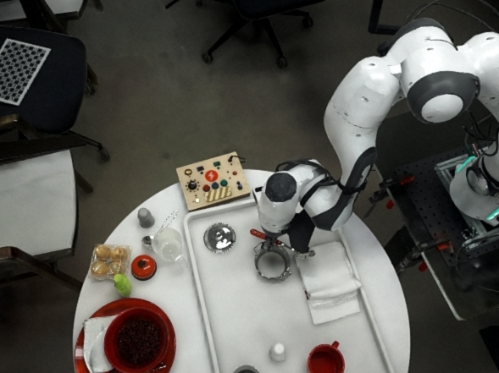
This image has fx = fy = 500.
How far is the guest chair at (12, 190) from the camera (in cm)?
175.4
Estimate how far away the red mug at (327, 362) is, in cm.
126.3
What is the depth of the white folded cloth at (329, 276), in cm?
138.0
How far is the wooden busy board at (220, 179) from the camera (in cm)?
152.3
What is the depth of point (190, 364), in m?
1.29
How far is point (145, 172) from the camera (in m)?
2.36
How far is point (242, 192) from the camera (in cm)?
149.3
